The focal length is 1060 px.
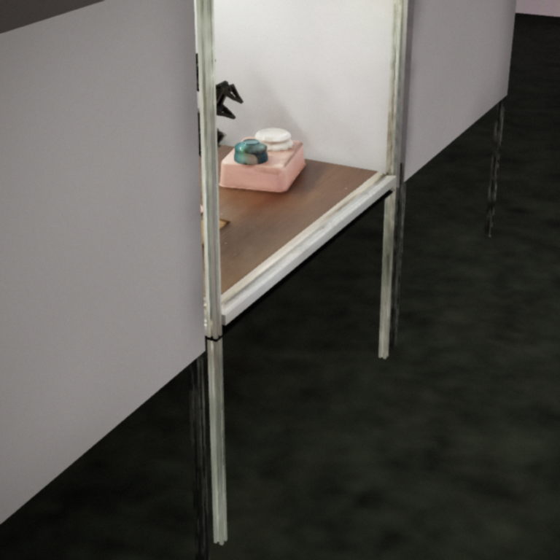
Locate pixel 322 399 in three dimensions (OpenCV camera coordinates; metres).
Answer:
(0.152, 0.424, 3.770)

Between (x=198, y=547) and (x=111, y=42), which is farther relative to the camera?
(x=198, y=547)

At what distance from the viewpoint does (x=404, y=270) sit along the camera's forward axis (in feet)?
15.516

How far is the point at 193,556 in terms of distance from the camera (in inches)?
119.00

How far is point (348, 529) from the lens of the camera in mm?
3127

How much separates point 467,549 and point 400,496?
29.7 cm

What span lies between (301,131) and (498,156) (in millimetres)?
1390

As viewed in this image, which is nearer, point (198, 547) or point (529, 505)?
point (198, 547)

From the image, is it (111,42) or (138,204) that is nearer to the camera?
(111,42)

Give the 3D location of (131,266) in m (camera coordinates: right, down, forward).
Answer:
(-0.323, -0.029, 2.313)

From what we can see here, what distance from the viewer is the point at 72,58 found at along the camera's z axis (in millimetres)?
1985

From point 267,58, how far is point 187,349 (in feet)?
5.028

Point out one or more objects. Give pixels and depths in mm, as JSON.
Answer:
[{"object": "pink compartment box", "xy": [260, 179], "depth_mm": 3499}, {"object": "white round container", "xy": [275, 137], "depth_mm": 3601}]

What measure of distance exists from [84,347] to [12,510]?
0.357 metres

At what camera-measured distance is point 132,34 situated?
7.014 feet

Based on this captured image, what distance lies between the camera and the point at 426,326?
425.6 centimetres

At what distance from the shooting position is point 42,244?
2.021m

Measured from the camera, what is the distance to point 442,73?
391.6 cm
